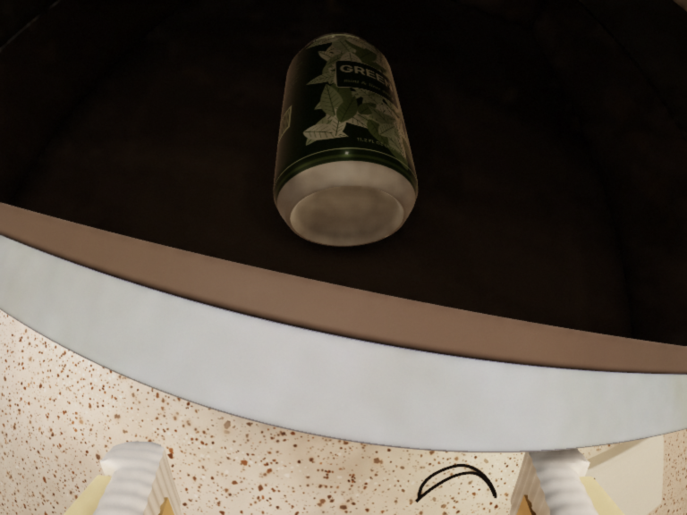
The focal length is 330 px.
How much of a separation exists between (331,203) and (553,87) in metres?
0.334

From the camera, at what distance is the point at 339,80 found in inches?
5.35

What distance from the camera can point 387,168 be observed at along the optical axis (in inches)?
4.79

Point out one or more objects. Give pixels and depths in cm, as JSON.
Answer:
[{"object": "green can", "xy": [365, 165], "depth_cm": 11.9}]

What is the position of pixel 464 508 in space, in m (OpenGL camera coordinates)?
(0.310, -0.641, -0.627)

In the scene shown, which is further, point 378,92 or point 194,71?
point 194,71

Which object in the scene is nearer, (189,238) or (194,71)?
(189,238)

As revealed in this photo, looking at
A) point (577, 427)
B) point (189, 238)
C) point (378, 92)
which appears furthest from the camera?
point (189, 238)

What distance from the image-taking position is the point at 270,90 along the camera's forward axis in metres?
0.224

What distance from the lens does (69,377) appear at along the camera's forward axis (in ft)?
2.124

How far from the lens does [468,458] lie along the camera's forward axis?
2.255ft

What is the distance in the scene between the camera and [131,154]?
188 mm

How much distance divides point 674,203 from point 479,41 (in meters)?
0.284

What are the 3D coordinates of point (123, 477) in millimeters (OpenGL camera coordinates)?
(-54, -54, -56)

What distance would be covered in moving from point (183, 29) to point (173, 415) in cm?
78.7

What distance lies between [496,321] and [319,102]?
4.52 inches

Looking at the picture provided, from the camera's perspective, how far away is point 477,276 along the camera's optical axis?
0.175 metres

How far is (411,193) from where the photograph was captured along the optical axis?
13.5 cm
